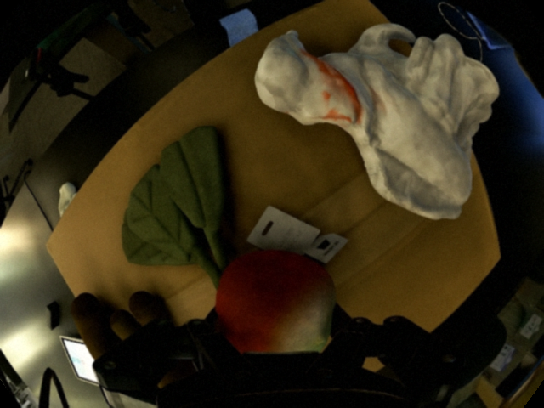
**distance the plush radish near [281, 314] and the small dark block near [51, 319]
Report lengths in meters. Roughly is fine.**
Straight line: 0.91 meters.

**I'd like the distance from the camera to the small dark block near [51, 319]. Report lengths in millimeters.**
Maybe 430 millimeters.

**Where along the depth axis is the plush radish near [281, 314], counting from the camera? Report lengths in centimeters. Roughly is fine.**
Depth: 11 centimeters.

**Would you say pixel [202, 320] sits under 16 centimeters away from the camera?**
yes

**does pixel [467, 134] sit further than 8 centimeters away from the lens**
yes

